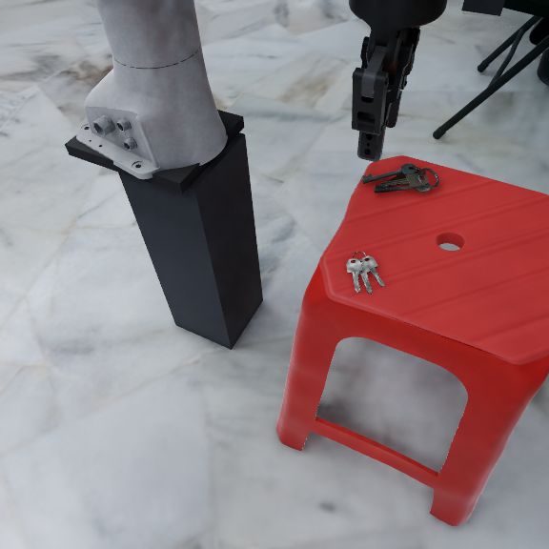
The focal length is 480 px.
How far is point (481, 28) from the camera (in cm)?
188.0
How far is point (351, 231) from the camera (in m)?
0.602
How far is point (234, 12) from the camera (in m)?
2.009
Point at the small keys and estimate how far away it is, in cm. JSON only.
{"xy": [358, 268], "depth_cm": 55.8}
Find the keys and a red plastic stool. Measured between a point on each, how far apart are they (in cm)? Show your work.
Keys: pixel (409, 175), depth ≈ 64.7 cm
Red plastic stool: pixel (502, 253), depth ≈ 57.4 cm
Difference in the image plane ≈ 14.2 cm
Depth difference = 64.7 - 57.4 = 7.3 cm
Distance = √(difference in the image plane² + depth difference²) = √(14.2² + 7.3²) = 16.0 cm
